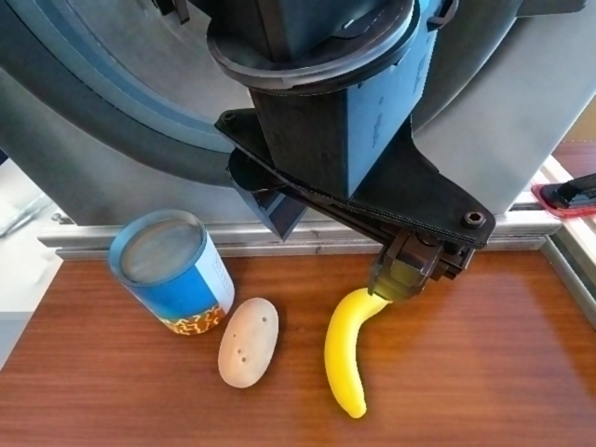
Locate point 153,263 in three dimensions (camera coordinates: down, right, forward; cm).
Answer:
(2.6, -9.4, 18.7)

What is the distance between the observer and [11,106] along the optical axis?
17.4 centimetres

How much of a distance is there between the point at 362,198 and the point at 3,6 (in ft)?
0.547

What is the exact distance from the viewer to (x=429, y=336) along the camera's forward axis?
221 millimetres

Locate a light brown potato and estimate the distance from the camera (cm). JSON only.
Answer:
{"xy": [253, 348], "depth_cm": 18.7}

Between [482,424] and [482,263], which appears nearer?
[482,424]

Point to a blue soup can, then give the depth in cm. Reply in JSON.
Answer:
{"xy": [184, 290], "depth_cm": 18.8}

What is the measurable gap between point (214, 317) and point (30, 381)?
143mm

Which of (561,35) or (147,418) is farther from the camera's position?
(147,418)

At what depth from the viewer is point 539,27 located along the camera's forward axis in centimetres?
14.0

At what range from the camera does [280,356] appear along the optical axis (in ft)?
0.715

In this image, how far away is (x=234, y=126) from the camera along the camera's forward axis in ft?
0.358

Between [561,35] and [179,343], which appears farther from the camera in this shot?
[179,343]

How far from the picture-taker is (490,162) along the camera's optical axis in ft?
0.658

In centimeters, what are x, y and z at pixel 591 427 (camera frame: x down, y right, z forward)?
(12.7, 18.2, 17.9)

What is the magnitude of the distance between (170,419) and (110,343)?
83 mm

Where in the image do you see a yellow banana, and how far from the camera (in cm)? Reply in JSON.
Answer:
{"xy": [352, 389], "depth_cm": 17.9}

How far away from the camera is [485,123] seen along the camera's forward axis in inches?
7.03

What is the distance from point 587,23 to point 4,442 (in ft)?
1.368

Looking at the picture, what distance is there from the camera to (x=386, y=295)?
11.9 cm
